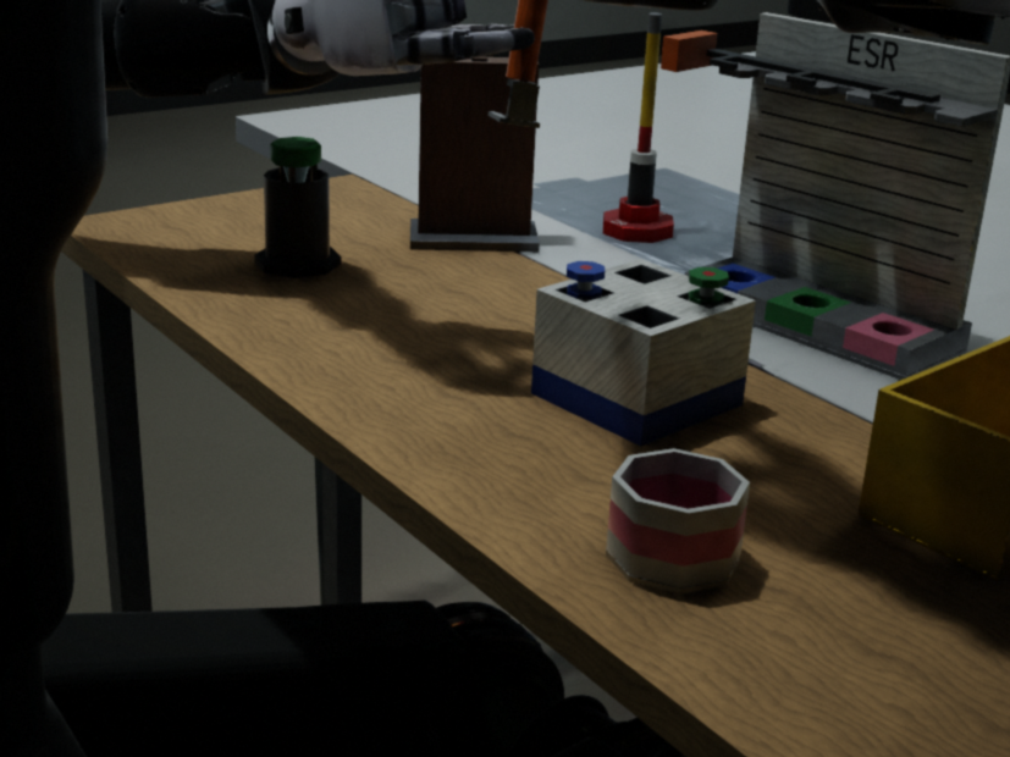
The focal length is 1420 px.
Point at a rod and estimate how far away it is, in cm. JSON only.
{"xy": [638, 171], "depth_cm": 112.2}
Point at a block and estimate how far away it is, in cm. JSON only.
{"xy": [632, 374], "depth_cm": 78.9}
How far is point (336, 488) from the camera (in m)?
1.354
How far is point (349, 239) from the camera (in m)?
1.119
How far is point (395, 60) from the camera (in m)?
0.804
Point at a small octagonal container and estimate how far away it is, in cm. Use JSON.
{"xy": [652, 507], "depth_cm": 64.9}
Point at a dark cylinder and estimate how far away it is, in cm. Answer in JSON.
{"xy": [292, 237], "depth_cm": 103.1}
